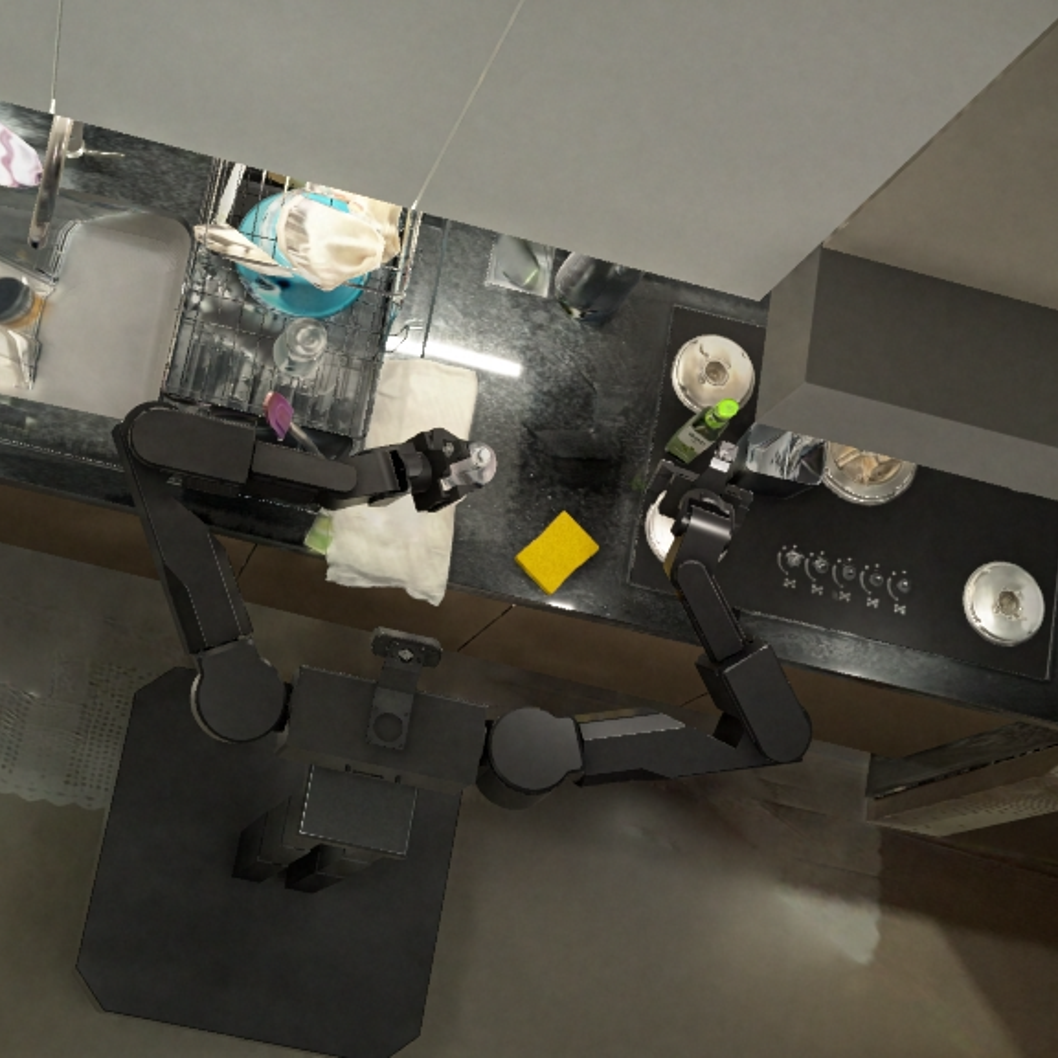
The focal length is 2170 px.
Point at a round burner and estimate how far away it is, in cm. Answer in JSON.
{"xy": [989, 608], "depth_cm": 336.1}
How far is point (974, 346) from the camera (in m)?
2.517
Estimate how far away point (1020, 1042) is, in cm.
418.5
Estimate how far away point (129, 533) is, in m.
3.660
